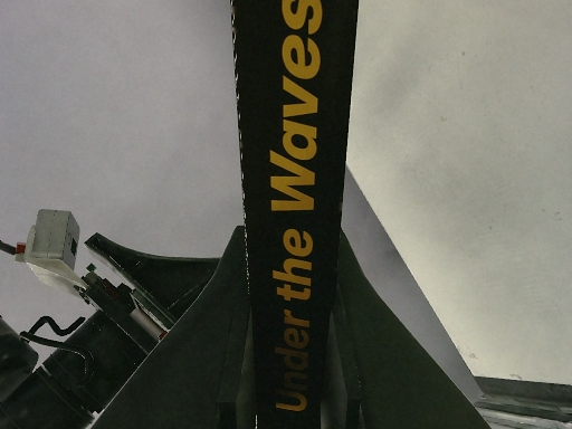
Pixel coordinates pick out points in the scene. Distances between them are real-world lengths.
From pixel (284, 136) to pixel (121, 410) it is 5.3 cm.
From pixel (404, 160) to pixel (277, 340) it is 48.0 cm.
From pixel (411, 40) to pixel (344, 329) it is 41.0 cm.
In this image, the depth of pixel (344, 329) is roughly 12.4 cm.
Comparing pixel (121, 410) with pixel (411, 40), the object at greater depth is pixel (411, 40).
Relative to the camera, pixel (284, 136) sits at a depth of 10.3 cm.
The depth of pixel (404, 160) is 59.8 cm.
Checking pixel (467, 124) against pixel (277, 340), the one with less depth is pixel (277, 340).
